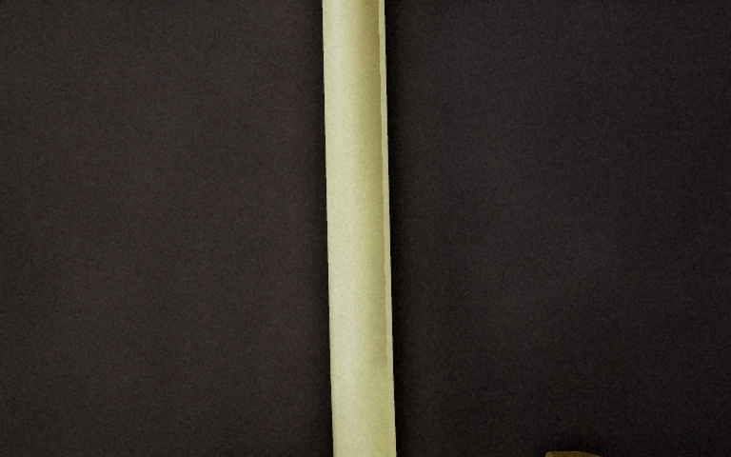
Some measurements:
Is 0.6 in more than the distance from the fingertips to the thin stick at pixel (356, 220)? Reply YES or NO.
NO

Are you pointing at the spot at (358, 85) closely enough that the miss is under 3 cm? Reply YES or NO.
NO

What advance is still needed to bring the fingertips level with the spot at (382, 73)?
about 2 cm

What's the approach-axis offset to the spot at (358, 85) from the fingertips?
about 2 cm

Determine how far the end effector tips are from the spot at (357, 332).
about 2 cm

